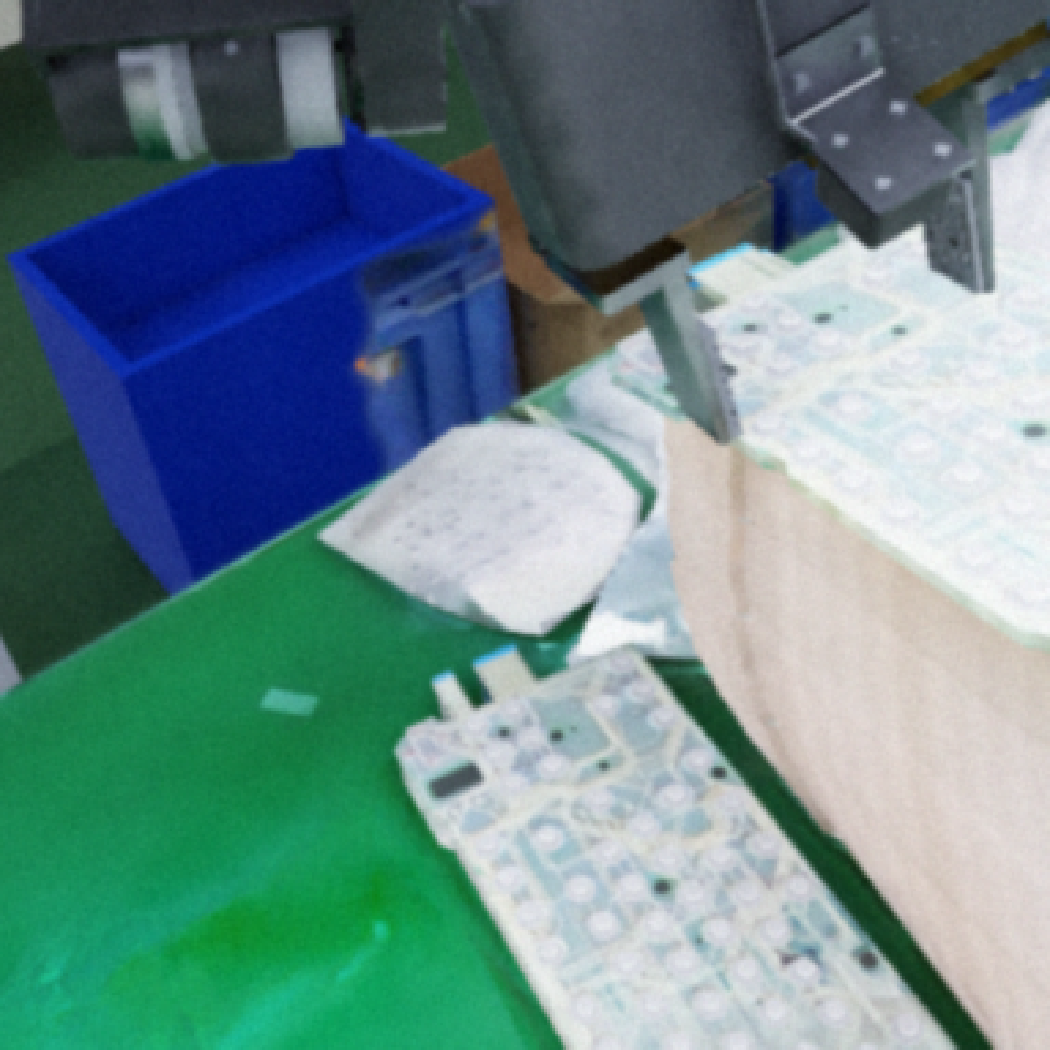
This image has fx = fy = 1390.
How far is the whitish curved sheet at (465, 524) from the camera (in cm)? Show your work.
Real span ≈ 7.0 cm
Opposite edges: (404, 531), (532, 518)
Span in pixels = √((532 − 404)² + (531 − 518)²) = 129 px
Distance = focal length × real span ÷ span in pixels = 1390 × 7.0 ÷ 129 = 75.4 cm
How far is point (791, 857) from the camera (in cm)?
56.9
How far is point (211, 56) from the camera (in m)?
0.534
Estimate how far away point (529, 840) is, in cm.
59.7
